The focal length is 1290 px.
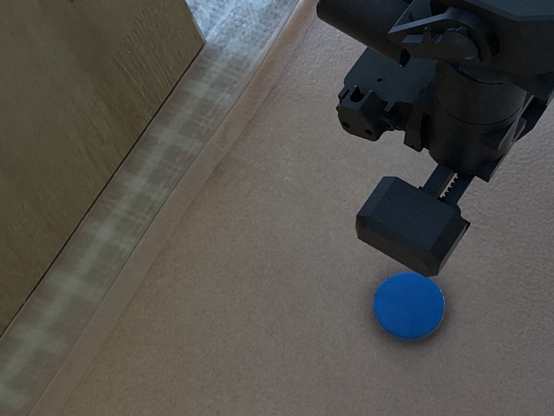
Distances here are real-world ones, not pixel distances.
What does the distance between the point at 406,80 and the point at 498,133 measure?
0.075m

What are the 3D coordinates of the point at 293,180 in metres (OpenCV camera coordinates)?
(0.014, -0.022, 1.044)

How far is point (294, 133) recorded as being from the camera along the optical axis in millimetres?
1063

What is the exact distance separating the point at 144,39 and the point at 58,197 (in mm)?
143

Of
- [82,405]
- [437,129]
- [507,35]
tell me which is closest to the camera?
[507,35]

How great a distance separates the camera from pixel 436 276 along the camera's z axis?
3.277 feet

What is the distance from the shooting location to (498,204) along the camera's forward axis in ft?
3.353

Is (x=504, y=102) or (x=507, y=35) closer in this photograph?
(x=507, y=35)

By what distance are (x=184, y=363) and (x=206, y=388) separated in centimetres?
2.6

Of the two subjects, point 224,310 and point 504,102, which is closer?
point 504,102

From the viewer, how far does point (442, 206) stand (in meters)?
0.813

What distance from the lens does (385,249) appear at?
823mm

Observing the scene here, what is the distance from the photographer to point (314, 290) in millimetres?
1001

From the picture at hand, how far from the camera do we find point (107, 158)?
1037 millimetres

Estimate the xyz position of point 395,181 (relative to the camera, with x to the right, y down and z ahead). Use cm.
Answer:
(7.5, -1.7, 82.2)

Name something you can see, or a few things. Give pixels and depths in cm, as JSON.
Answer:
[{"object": "blue disc", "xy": [410, 298], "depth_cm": 97.7}]

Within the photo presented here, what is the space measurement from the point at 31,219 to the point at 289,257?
0.201 m

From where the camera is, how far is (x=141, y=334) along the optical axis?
0.995m
